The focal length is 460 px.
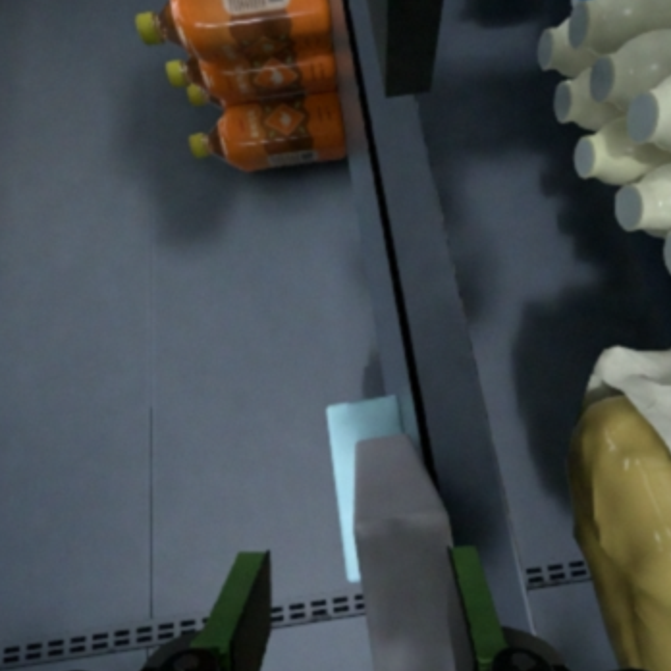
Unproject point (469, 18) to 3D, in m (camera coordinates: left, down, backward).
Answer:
(-0.233, -0.549, -0.749)

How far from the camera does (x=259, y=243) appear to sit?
67.2 cm

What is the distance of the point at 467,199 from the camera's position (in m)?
0.660

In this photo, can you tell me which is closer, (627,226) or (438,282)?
(438,282)

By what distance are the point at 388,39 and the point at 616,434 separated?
25.8 cm

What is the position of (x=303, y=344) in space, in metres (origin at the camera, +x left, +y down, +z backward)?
(0.040, 0.009, -0.626)

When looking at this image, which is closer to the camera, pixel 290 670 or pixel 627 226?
pixel 627 226

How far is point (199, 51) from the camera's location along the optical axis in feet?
1.708

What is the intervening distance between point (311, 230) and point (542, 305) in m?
0.343

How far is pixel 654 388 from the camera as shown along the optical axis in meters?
0.260

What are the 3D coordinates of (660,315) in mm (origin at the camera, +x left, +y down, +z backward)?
(-435, -29, -584)

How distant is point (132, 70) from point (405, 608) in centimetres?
90.0

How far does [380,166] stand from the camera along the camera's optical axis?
26.4 cm

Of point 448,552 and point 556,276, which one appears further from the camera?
point 556,276

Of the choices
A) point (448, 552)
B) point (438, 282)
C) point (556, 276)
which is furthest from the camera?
point (556, 276)

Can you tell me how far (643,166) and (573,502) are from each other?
0.327 m

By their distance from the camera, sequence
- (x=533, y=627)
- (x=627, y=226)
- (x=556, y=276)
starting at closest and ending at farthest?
(x=533, y=627), (x=627, y=226), (x=556, y=276)

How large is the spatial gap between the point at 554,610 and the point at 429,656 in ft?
1.466

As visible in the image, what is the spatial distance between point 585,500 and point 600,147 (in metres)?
0.335

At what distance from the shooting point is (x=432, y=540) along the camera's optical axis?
0.165 m

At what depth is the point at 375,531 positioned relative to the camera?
0.166 meters

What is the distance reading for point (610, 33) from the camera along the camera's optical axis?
39.9 centimetres

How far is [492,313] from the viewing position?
2.010ft
